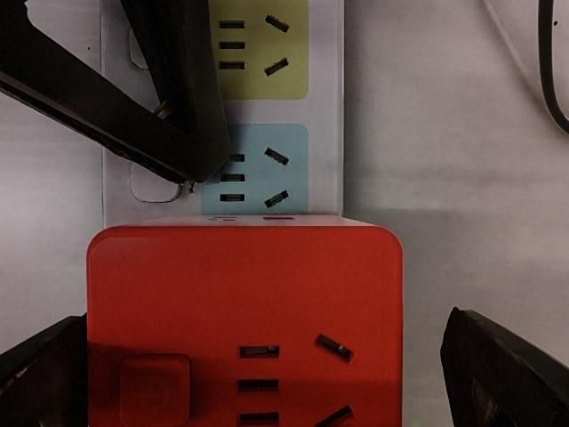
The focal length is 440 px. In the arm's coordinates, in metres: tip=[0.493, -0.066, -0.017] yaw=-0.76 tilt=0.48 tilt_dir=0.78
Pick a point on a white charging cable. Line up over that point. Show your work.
White charging cable: at (500, 28)
Where the gripper would land: (275, 294)
Gap right in the picture ≈ 0.084 m
Gap up in the picture ≈ 0.094 m
Picture right, in the arm's axes = (cos(yaw), sin(yaw)) = (cos(-0.76), sin(-0.76)) = (0.725, -0.689)
Picture up, in the arm's axes = (-sin(yaw), cos(yaw)) = (0.689, 0.725)
Move = gap right * picture right + gap up * picture up = 0.084 * (0.725, -0.689) + 0.094 * (0.689, 0.725) = (0.126, 0.010) m
Target = tip + move = (0.493, -0.066) + (0.126, 0.010) = (0.619, -0.056) m
Length of the move = sqrt(0.126^2 + 0.010^2) = 0.126 m
Lined up already (within 0.02 m)? 0.126 >= 0.02, so no
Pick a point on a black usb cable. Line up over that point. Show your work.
Black usb cable: at (554, 108)
Where the gripper would land: (275, 294)
Gap right in the picture ≈ 0.096 m
Gap up in the picture ≈ 0.061 m
Picture right, in the arm's axes = (cos(yaw), sin(yaw)) = (cos(-0.76), sin(-0.76)) = (0.725, -0.689)
Picture up, in the arm's axes = (-sin(yaw), cos(yaw)) = (0.689, 0.725)
Move = gap right * picture right + gap up * picture up = 0.096 * (0.725, -0.689) + 0.061 * (0.689, 0.725) = (0.112, -0.022) m
Target = tip + move = (0.493, -0.066) + (0.112, -0.022) = (0.605, -0.088) m
Length of the move = sqrt(0.112^2 + (-0.022)^2) = 0.114 m
Lined up already (within 0.02 m)? 0.114 >= 0.02, so no
